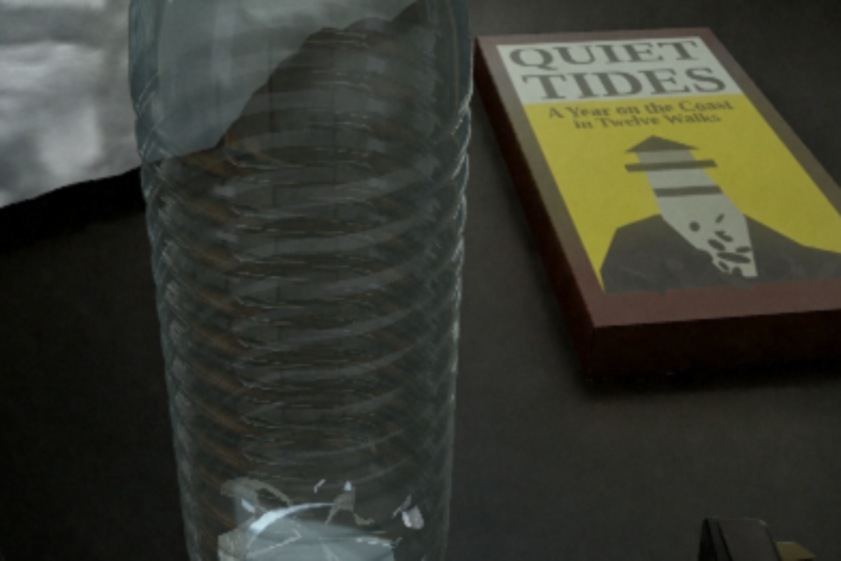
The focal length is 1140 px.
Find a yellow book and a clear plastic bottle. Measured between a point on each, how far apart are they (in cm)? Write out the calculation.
Yellow book: at (664, 170), depth ≈ 39.2 cm
Clear plastic bottle: at (287, 377), depth ≈ 20.2 cm
Difference in the image plane ≈ 11.4 cm
Depth difference = 39.2 - 20.2 = 19.0 cm
Total distance = sqrt(difference in the image plane^2 + depth difference^2) = sqrt(11.4^2 + 19.0^2) = 22.2 cm
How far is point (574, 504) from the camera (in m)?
0.292
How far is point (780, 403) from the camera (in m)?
0.325
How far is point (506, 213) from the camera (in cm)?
40.4
